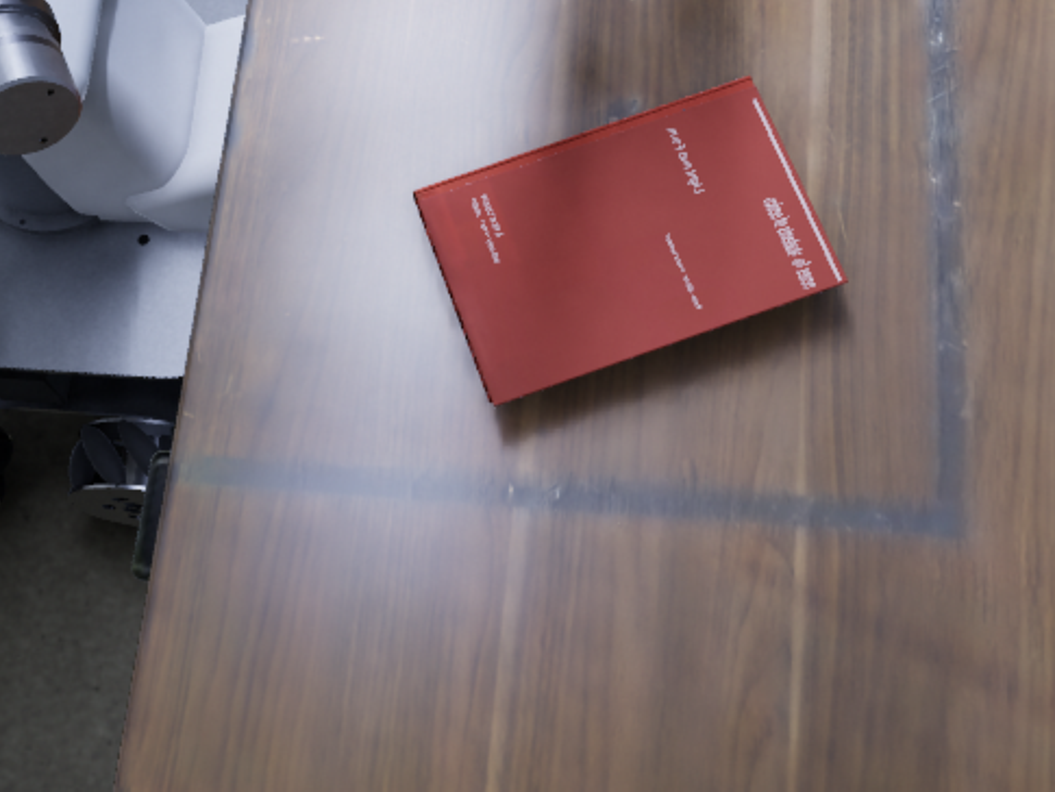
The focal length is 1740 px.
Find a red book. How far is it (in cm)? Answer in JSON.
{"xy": [518, 255], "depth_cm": 111.0}
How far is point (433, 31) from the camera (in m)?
1.221
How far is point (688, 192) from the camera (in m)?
1.118
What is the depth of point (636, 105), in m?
1.186
